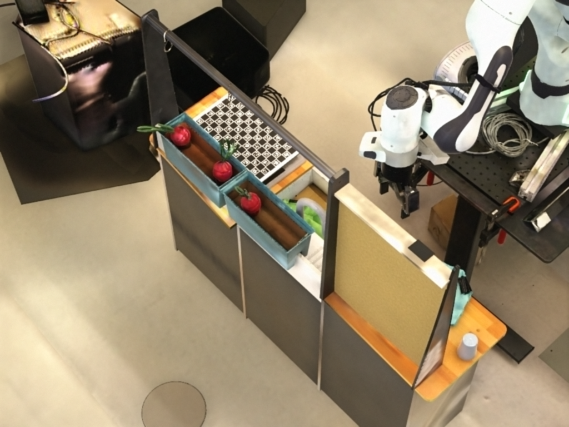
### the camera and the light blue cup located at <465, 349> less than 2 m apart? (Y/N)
N

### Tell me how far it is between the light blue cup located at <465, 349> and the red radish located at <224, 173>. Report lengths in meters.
0.77

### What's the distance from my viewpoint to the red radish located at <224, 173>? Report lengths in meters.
2.78

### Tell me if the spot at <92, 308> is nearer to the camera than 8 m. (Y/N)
Y

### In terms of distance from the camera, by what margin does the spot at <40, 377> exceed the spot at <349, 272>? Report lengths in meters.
0.65

